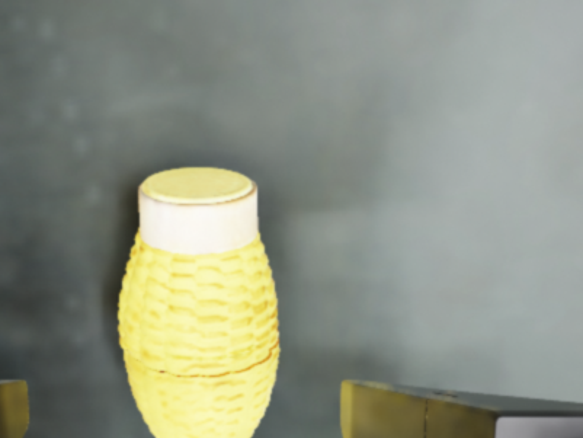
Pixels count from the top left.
The toy corn cob seen at <195, 319> is at a depth of 5.9 inches.
In camera coordinates, the spot at pixel <157, 216> has a depth of 5.8 inches.
The spot at pixel <489, 352> sits 7.6 inches from the camera.
The depth of the spot at pixel <61, 364> is 7.7 inches.
The estimated depth of the spot at pixel <573, 48> from the camera is 6.5 inches.
The segment joining the toy corn cob seen at <195, 319> and the spot at pixel <573, 48> has a length of 4.2 inches.
